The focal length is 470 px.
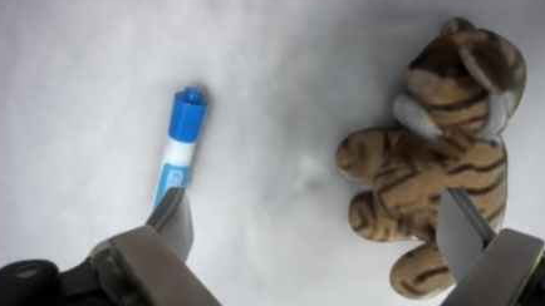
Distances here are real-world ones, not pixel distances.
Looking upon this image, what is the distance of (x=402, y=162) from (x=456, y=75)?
0.153ft

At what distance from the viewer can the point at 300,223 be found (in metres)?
0.300

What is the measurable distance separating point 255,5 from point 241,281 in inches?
7.08

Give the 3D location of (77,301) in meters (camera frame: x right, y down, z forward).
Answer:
(-0.045, 0.035, 0.111)

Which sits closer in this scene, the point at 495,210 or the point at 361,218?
the point at 495,210

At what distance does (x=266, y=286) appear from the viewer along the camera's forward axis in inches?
12.60

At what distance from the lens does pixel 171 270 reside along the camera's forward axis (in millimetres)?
98

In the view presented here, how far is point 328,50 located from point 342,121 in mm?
41

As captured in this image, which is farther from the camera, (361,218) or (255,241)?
(255,241)

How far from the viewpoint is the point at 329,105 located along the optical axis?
26.9cm

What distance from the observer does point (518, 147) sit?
0.891 ft

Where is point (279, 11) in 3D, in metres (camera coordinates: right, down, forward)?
(0.004, -0.075, 0.251)

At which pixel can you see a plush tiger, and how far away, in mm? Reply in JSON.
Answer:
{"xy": [487, 88], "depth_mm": 196}

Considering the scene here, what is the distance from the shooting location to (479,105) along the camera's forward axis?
20.5cm

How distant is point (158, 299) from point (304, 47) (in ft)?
0.630

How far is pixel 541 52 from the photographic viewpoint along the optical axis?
250 millimetres

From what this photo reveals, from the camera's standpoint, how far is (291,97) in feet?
0.880

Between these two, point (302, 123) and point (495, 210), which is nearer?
point (495, 210)
